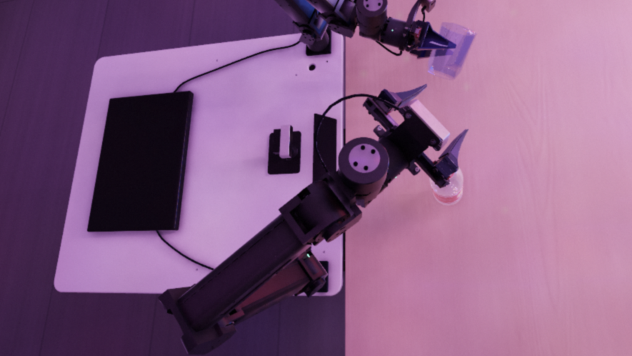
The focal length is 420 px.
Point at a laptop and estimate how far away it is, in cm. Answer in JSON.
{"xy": [141, 126], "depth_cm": 115.2}
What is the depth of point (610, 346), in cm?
78.3
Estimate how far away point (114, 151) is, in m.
1.149
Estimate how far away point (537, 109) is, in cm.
93.7
